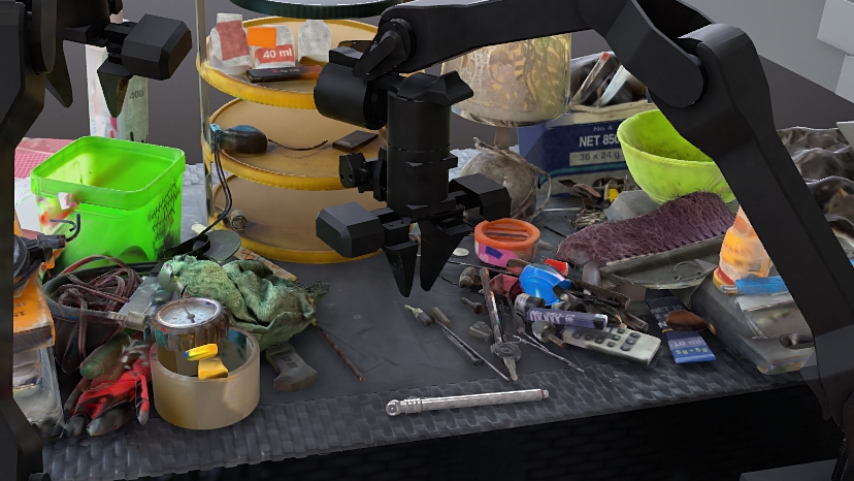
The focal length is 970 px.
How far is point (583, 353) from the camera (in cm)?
90.7
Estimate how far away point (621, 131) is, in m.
1.082
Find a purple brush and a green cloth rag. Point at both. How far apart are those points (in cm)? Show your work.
Purple brush: at (615, 246), depth ≈ 97.5 cm
Green cloth rag: at (239, 292), depth ≈ 82.9 cm
Difference across the image ≈ 35.3 cm
Depth difference = 97.5 - 82.9 = 14.6 cm
Total distance = √(difference across the image² + depth difference²) = √(35.3² + 14.6²) = 38.2 cm
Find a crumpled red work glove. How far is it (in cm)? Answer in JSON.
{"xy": [107, 403], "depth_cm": 76.0}
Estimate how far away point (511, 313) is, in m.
0.969
